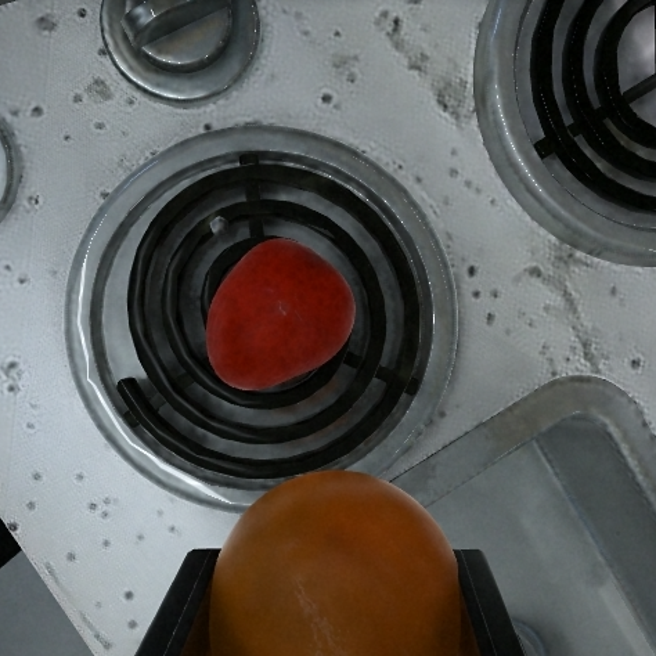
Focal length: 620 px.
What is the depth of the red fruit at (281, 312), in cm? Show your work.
Actual size ≈ 4.5 cm
Endpoints: (218, 376), (330, 264)
Apparent size = √((330 - 218)² + (376 - 264)²) = 158 px
Distance = focal length · actual size / apparent size = 620 · 4.5 / 158 = 17.7 cm
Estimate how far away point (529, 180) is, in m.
0.218
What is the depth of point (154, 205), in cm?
21.0
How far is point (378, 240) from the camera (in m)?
0.207
